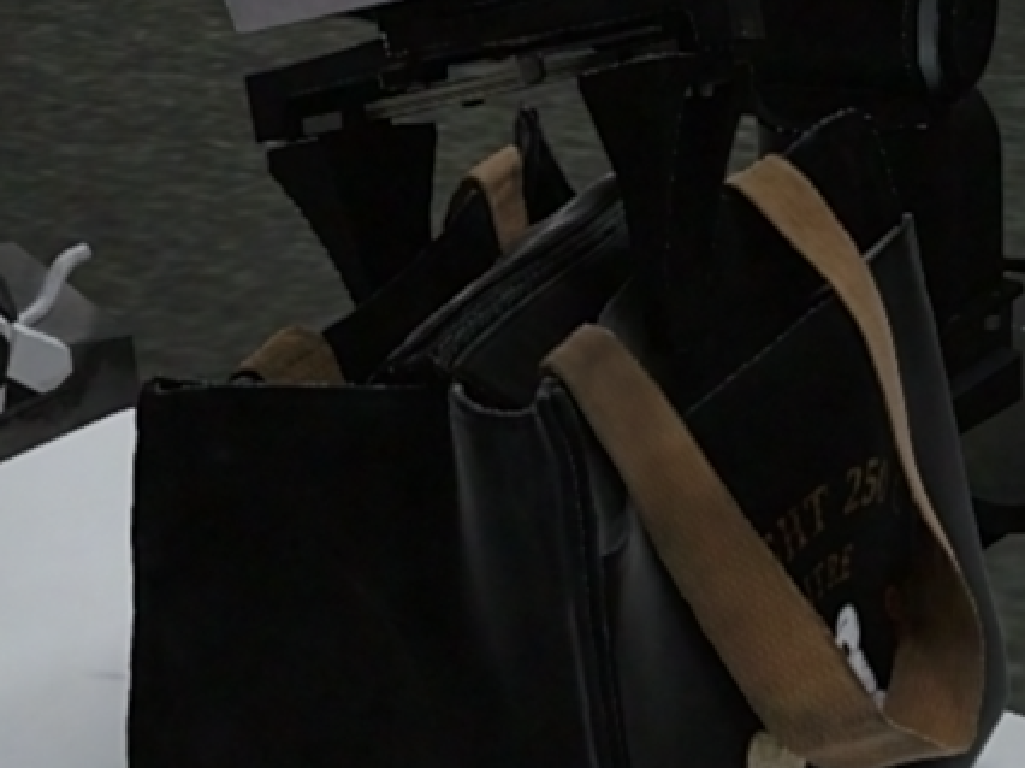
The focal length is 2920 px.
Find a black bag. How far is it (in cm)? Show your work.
Pixel: (725, 660)
Endpoints: (132, 620), (1002, 639)
Apparent size = sqrt((1002 - 132)^2 + (639 - 620)^2) = 870 px
Physical size ≈ 23.3 cm
Depth = focal length * physical size / apparent size = 2920 * 23.3 / 870 = 78.2 cm
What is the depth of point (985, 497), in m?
1.05
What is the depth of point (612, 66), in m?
0.71
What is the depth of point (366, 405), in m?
0.70
